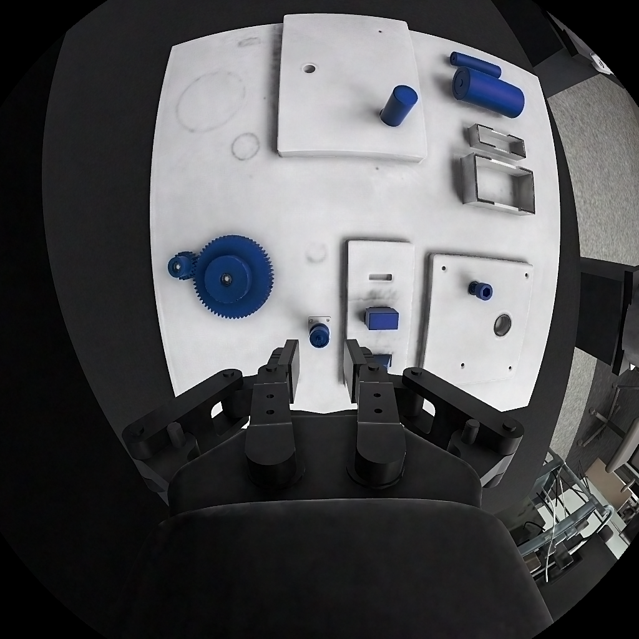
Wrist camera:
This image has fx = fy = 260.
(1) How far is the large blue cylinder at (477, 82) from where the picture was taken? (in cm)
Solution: 11.7 centimeters
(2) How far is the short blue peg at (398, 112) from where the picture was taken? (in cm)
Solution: 12.7 centimeters
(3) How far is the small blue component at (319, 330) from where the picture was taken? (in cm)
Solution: 17.7 centimeters
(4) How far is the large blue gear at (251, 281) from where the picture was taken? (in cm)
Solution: 18.1 centimeters
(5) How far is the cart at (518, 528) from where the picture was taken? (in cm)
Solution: 66.0 centimeters
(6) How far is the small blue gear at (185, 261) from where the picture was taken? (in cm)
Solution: 17.1 centimeters
